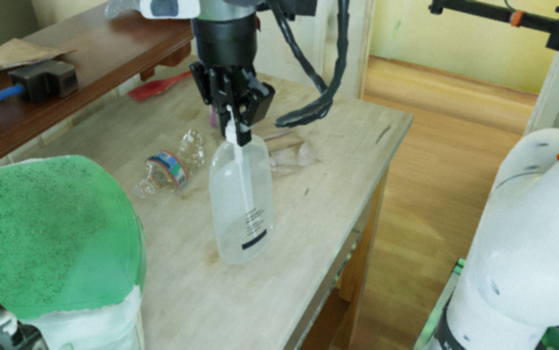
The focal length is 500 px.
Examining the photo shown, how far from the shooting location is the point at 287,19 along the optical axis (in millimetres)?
601

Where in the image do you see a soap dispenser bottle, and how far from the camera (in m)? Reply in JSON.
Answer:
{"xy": [247, 200], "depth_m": 0.704}

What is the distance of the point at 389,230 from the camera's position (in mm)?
2121

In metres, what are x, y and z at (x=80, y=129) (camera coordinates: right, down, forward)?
(-0.437, -0.101, 1.094)

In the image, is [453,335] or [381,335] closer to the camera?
[453,335]

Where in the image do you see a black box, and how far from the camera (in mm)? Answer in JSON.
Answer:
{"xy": [34, 75], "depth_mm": 852}

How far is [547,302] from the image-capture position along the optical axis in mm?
420

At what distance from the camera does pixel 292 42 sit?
57.0 centimetres

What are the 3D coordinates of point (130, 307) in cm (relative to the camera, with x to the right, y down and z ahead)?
(-14.8, 13.2, 49.5)

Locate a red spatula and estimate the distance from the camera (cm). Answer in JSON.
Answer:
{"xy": [153, 86], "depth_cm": 122.7}

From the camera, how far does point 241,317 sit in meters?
0.729

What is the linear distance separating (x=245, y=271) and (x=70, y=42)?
656mm

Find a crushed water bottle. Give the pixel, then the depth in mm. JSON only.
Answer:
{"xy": [182, 165], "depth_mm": 945}

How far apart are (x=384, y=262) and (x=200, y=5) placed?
162.6 centimetres

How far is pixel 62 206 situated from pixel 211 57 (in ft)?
0.789

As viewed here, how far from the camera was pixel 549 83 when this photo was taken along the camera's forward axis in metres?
2.091

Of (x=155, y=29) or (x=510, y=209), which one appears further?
(x=155, y=29)

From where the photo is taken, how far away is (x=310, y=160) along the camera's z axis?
102.0 centimetres

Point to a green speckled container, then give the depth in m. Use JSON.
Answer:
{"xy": [93, 284], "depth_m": 0.494}

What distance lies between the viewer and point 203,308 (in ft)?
2.424

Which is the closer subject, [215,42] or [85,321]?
[85,321]

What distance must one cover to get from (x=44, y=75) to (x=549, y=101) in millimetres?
2005
